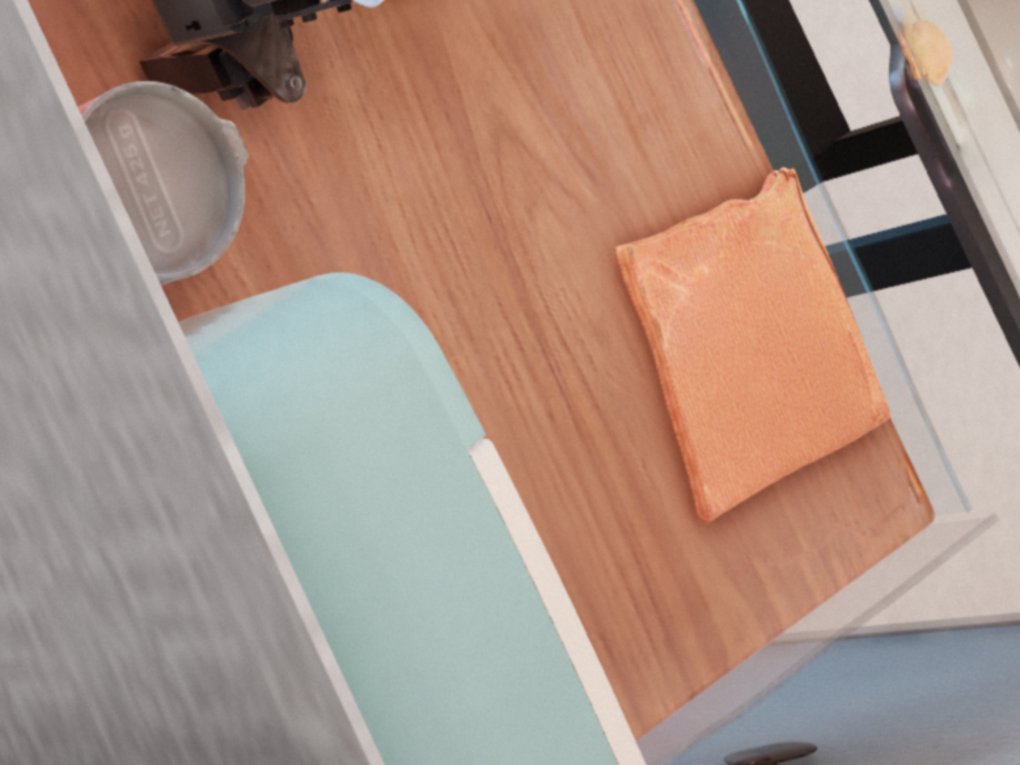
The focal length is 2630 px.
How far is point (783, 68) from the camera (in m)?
1.805
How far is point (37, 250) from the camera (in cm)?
73.3
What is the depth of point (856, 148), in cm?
179.4
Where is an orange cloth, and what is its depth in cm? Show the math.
Pixel: (743, 320)
Edges: (695, 216), (797, 469)
Apparent size = √((797 − 695)² + (469 − 216)²) = 273 px
Actual size ≈ 10.8 cm
Distance from the camera = focal length × actual size / apparent size = 2630 × 10.8 / 273 = 104.0 cm
